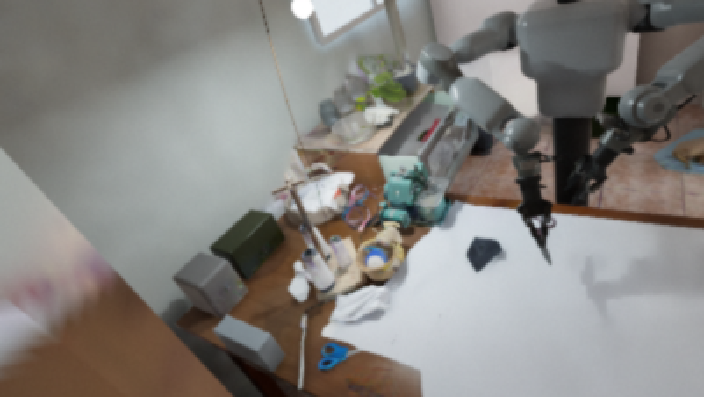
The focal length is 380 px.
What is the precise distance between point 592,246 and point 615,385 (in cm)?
42.4

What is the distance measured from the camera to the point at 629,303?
94.9cm

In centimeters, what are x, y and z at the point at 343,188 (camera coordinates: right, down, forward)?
(-3.3, -4.3, 162.0)

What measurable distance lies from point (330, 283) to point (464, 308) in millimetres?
443

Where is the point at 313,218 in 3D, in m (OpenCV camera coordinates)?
(-0.158, 0.082, 1.617)

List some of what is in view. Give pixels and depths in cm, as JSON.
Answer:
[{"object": "basket decoration", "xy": [394, 246], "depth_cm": 127.6}, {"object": "potted plant", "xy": [408, 72], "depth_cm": 200.0}, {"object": "blue scissors", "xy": [341, 355], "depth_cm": 110.9}, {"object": "green overlock sewing machine", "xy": [415, 201], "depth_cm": 139.6}, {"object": "dark green box", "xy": [255, 234], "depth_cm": 151.7}]

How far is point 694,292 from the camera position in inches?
35.94

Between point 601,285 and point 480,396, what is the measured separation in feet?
1.499

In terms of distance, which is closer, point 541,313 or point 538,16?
point 541,313

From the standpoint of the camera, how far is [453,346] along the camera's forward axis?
1020 millimetres

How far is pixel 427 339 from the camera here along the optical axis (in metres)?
1.062

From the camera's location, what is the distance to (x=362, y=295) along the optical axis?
3.969ft

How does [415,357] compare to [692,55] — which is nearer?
[692,55]

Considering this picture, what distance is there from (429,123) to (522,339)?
1.266m

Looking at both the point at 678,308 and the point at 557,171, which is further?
the point at 557,171

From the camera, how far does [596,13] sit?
1.034 meters

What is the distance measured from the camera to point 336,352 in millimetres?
1123

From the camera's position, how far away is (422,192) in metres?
1.415
